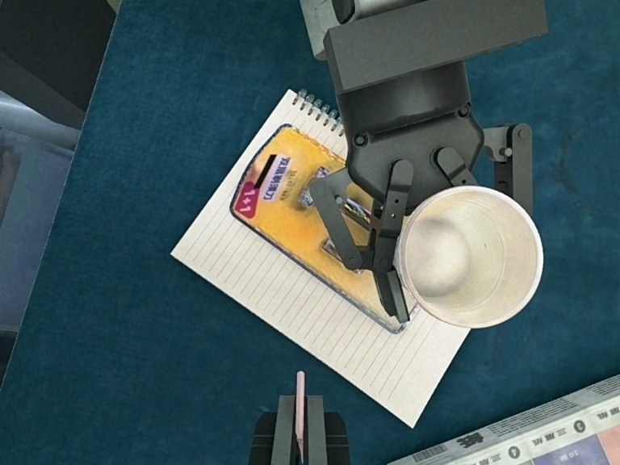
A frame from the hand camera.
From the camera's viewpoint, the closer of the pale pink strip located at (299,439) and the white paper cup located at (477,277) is the pale pink strip.
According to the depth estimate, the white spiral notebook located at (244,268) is 38.6 centimeters from the camera.
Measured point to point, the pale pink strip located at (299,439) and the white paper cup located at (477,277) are 18.4 centimeters apart.
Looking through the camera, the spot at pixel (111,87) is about 41.4 centimeters away.
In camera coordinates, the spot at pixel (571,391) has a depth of 38.0 centimeters.
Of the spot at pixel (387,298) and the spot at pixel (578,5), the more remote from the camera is the spot at pixel (578,5).
